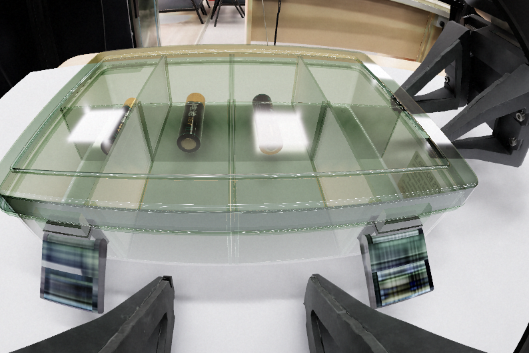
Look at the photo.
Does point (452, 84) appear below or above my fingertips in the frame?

above

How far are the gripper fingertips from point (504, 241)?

16.4 cm

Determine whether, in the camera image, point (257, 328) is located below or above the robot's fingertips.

below

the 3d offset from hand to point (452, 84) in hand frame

right: 16.3 cm / up: 7.9 cm / forward: 8.5 cm

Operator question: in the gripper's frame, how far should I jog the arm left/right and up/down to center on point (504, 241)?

right: 16.4 cm / down: 1.1 cm

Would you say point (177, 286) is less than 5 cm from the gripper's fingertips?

yes

